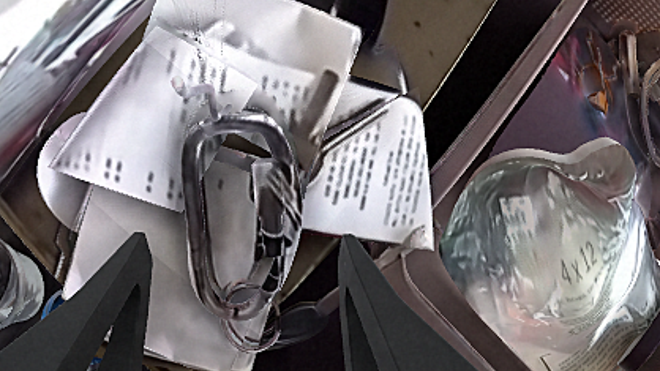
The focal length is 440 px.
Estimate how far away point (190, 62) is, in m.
0.15
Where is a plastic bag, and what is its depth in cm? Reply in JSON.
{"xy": [573, 210], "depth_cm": 18.2}
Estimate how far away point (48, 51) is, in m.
0.15
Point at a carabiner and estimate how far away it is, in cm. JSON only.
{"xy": [270, 185], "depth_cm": 14.3}
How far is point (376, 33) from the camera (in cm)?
19.7
